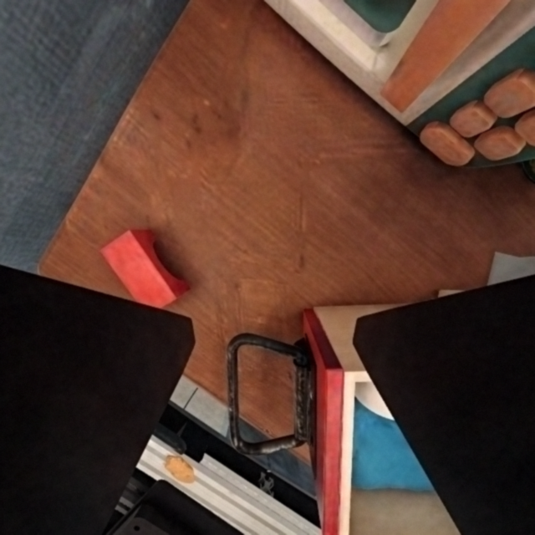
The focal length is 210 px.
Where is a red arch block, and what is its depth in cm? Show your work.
Pixel: (135, 275)
Edges: (121, 234), (168, 304)
Apparent span = √((168 − 121)² + (304 − 234)²) = 84 px
Actual span ≈ 6.0 cm
Distance = focal length × actual span ÷ apparent span = 210 × 6.0 ÷ 84 = 15.0 cm
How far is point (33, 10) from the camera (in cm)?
14.3
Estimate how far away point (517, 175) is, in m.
0.164
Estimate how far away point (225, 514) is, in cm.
22.6
